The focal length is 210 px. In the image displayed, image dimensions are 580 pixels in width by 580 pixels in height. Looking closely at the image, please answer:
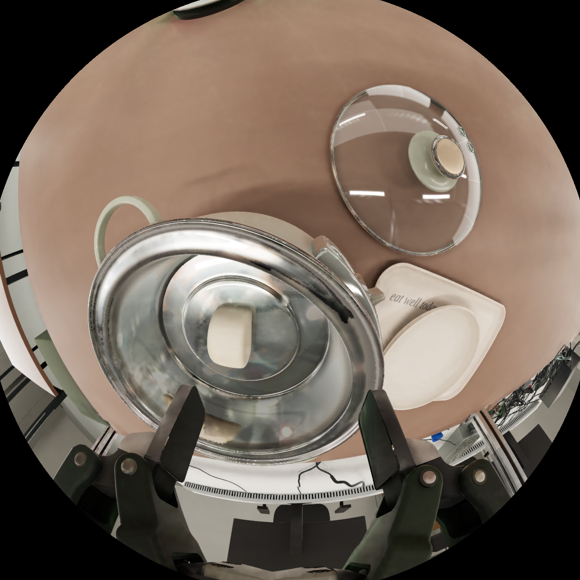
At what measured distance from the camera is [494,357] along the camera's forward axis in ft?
0.946

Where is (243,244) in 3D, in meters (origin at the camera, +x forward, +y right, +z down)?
(0.097, -0.022, -0.022)

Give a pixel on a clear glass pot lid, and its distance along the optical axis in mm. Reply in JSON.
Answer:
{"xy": [398, 187], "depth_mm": 173}

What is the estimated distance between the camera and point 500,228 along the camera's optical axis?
0.657ft

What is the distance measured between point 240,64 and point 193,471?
3.683ft

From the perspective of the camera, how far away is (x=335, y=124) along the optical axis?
0.172m

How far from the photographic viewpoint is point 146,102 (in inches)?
6.11

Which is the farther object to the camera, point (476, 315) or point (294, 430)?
point (476, 315)

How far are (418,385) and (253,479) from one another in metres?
0.654

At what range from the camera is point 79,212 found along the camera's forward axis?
20.7 centimetres

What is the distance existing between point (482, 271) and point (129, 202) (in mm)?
422

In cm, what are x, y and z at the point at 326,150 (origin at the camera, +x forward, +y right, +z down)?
(18.9, 3.9, -15.0)

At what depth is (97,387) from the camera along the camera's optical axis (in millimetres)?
360

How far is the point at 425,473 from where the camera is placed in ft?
0.107

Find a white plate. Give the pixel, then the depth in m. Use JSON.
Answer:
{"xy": [440, 334], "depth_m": 0.255}

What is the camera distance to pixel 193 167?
19.6 cm

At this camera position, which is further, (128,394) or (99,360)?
(128,394)

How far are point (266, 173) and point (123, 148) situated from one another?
0.723 feet

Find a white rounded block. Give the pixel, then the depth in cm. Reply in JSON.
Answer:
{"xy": [227, 322], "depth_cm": 17.4}

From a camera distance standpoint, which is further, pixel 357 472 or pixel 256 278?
pixel 357 472
